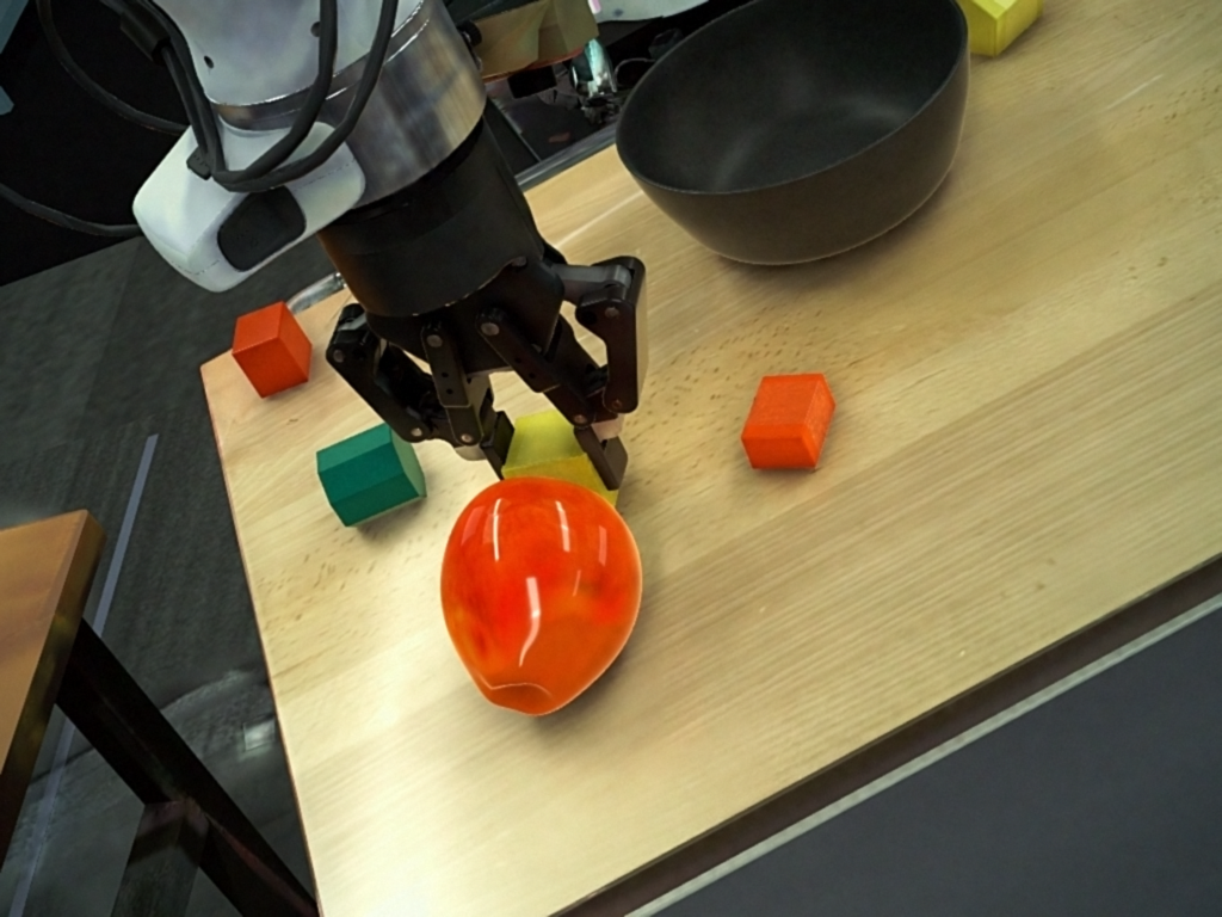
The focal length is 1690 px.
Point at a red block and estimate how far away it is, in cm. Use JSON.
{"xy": [273, 340], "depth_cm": 85.9}
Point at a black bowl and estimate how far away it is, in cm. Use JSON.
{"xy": [852, 142], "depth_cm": 84.1}
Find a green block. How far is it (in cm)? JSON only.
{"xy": [383, 486], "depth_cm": 75.0}
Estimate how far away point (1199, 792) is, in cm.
65.4
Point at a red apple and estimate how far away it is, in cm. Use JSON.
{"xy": [538, 614], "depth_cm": 60.8}
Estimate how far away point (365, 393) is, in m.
0.689
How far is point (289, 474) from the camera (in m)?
0.827
